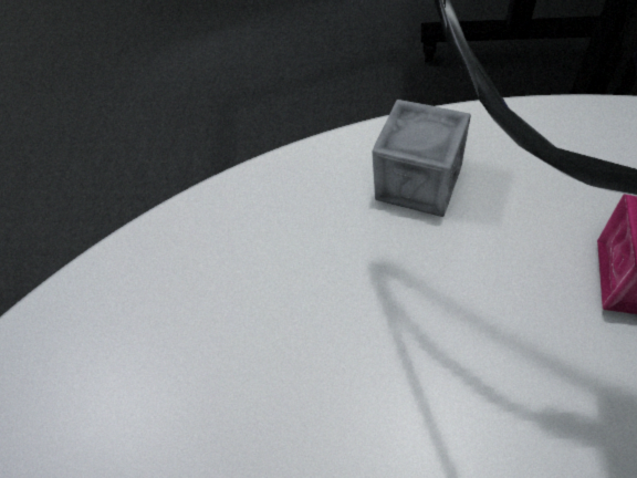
- Looking at this photo, what's the depth of the grey cube near [432, 152]?
- approximately 12.4 inches
- From where the camera sits, does point [210, 374] lie nearer than point [564, 14]? Return a boolean.
- true
- Which one is more in the foreground, point [17, 212] or point [524, 427]?
- point [524, 427]
- Depth to point [531, 87], please.
- approximately 56.7 inches
- How far apart, point to point, are point [17, 212] and the grey cube near [432, 152]?
- approximately 59.5 inches
- Which object lies further away from the lens, point [373, 247] or point [53, 112]?
- point [53, 112]
